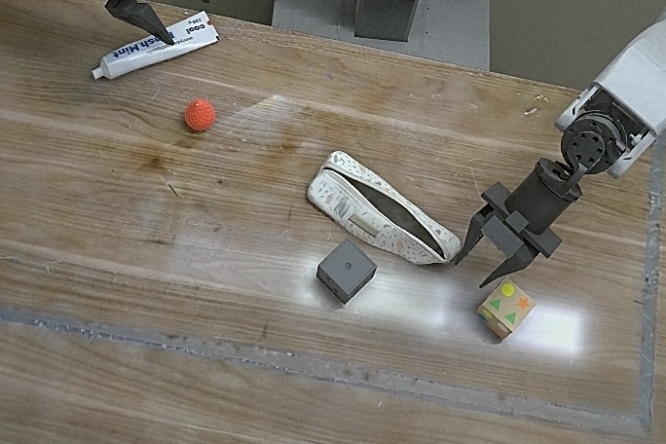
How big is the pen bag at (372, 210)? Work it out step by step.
True span ~ 20.0 cm
Edge pixels: (319, 170), (439, 262)
Apparent span = sqrt((439 - 319)**2 + (262 - 170)**2) = 151 px
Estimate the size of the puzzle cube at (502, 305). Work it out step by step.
True span ~ 5.0 cm
Edge pixels: (489, 294), (520, 322)
Apparent span = sqrt((520 - 489)**2 + (322 - 294)**2) = 42 px
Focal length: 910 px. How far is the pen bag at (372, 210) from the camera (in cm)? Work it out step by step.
Distance = focal length * true span / apparent span = 910 * 20.0 / 151 = 120.5 cm
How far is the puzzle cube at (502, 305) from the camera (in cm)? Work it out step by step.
Distance = focal length * true span / apparent span = 910 * 5.0 / 42 = 108.3 cm
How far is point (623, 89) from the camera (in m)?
0.99
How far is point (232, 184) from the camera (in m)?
1.22
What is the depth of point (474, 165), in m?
1.27
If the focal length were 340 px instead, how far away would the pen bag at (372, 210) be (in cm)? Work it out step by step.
Distance = focal length * true span / apparent span = 340 * 20.0 / 151 = 45.0 cm
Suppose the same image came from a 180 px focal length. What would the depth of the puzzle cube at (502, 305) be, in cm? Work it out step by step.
Distance = focal length * true span / apparent span = 180 * 5.0 / 42 = 21.4 cm
